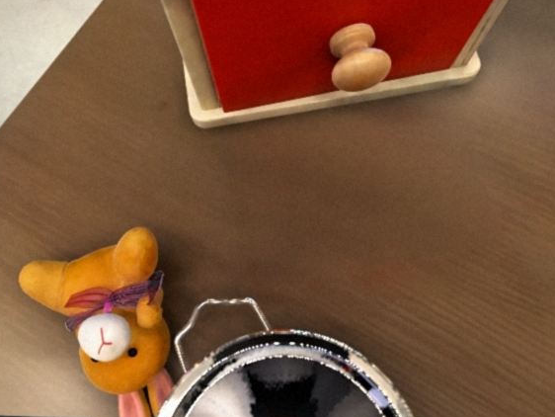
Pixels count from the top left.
> Farther one, the silver pot at pixel (x=181, y=334) or the surface at (x=180, y=126)?
surface at (x=180, y=126)
> Less than 0.1 m between the lens and the orange toy at pixel (x=112, y=333)?
Nope.
> whats closer to the camera the surface at (x=474, y=148) or the surface at (x=102, y=266)
surface at (x=102, y=266)
